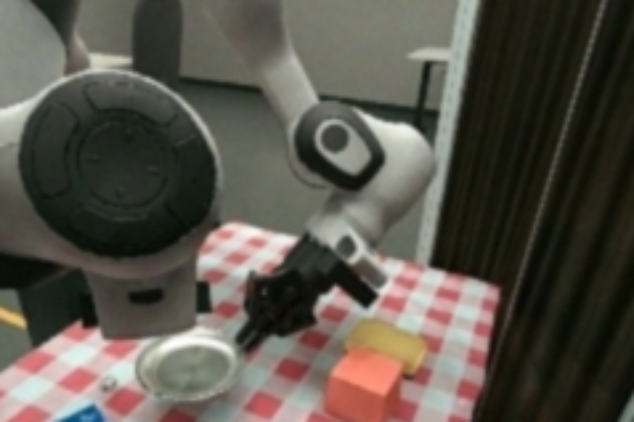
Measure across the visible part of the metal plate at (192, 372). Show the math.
Actual span ≈ 13.4 cm
Edges: (138, 381), (241, 350)
Apparent span = √((241 - 138)² + (381 - 350)²) = 108 px
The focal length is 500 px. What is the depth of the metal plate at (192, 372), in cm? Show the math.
Distance from the camera = focal length × actual span / apparent span = 500 × 13.4 / 108 = 62.0 cm
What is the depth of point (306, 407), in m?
0.65
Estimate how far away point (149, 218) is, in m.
0.19
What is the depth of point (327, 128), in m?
0.57
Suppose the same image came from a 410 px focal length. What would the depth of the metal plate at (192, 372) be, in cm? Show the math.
Distance from the camera = focal length × actual span / apparent span = 410 × 13.4 / 108 = 50.9 cm
